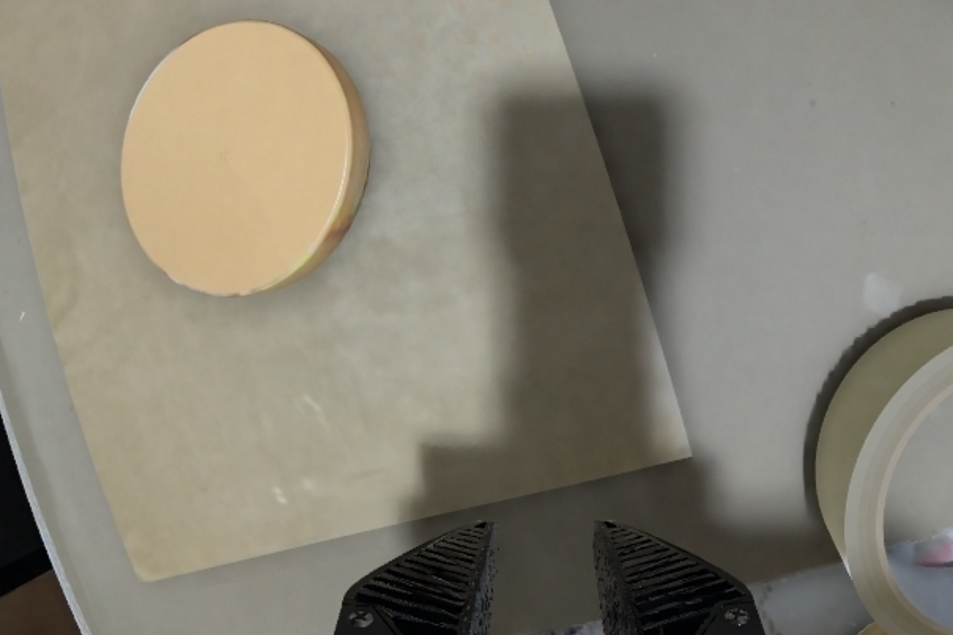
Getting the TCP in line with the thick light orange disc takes 100 mm to the left and 97 mm up.
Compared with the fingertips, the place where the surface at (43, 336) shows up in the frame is higher.
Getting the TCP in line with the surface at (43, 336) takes 211 mm to the left and 23 mm up.
